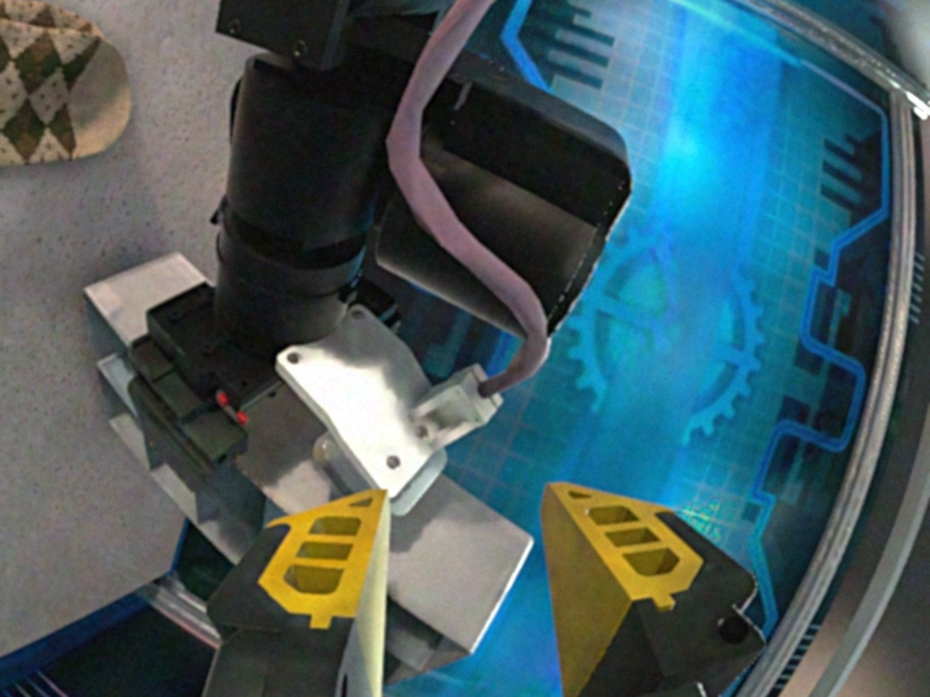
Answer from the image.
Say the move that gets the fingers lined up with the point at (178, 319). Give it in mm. 113 mm to the left and 26 mm up
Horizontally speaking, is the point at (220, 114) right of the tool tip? no
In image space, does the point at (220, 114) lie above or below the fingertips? above
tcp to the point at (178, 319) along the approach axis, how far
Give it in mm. 66 mm
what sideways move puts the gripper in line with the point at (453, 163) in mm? 4 mm to the left
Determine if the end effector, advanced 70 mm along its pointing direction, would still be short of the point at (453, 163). no
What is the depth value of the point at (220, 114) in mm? 365 mm
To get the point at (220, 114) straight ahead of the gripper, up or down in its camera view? up
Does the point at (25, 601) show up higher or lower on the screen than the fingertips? lower
